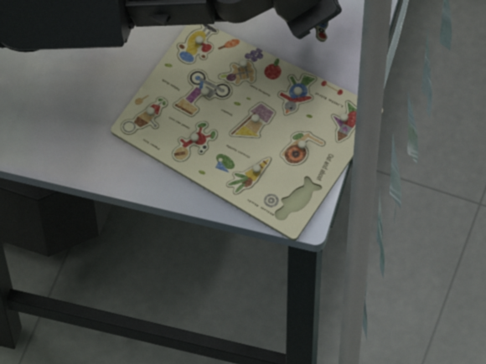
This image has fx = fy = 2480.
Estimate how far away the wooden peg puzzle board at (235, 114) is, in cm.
336.1
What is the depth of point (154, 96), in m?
3.274
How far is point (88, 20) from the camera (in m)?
3.024
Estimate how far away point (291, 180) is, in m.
3.227
